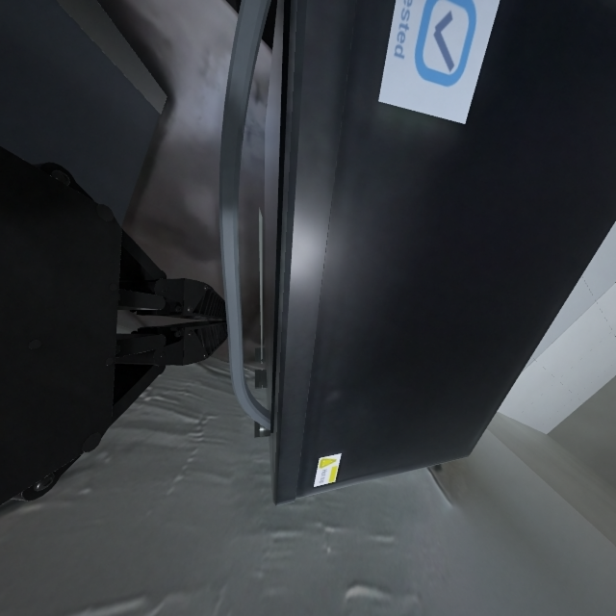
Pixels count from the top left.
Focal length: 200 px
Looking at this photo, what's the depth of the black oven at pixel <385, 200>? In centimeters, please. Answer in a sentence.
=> It's roughly 11.2 cm from the lens.
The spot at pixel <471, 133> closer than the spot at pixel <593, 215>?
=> yes
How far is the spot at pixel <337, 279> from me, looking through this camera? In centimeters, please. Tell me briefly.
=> 12.5 cm, roughly.
